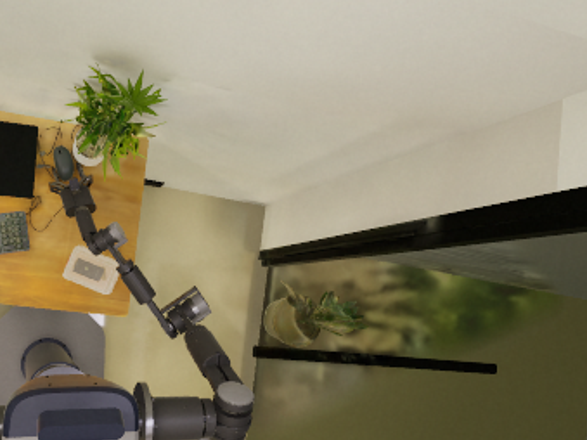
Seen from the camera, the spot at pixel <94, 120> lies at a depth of 4.7 ft.
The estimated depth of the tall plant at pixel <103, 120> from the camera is 4.9 ft.
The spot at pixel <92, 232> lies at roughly 5.1 ft from the camera.
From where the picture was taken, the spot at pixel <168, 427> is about 4.0 ft away.
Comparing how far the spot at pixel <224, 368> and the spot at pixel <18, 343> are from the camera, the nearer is the spot at pixel <224, 368>.
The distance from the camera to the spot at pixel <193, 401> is 4.2 ft.
